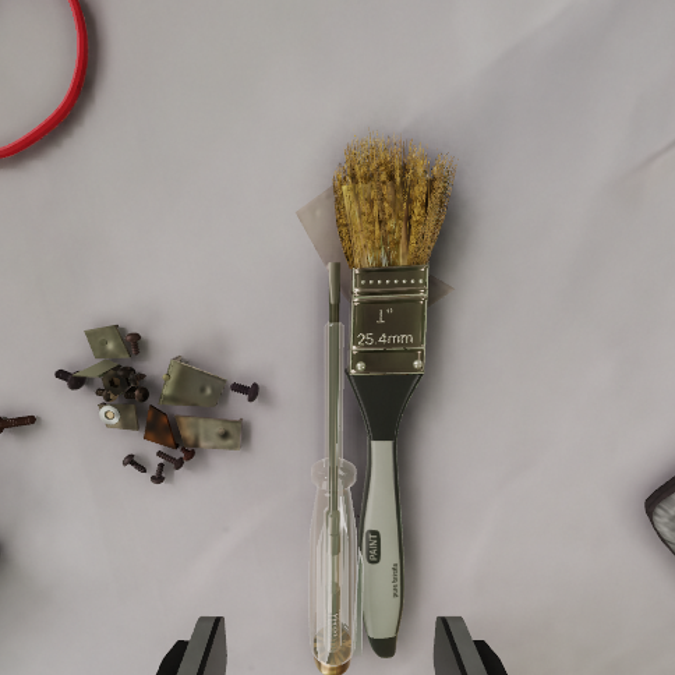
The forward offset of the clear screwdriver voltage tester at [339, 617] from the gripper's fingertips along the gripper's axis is one inch.
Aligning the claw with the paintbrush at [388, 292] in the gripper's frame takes one inch to the right and four inches up.
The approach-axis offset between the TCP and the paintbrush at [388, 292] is one inch.
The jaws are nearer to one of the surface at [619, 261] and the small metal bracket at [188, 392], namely the small metal bracket at [188, 392].
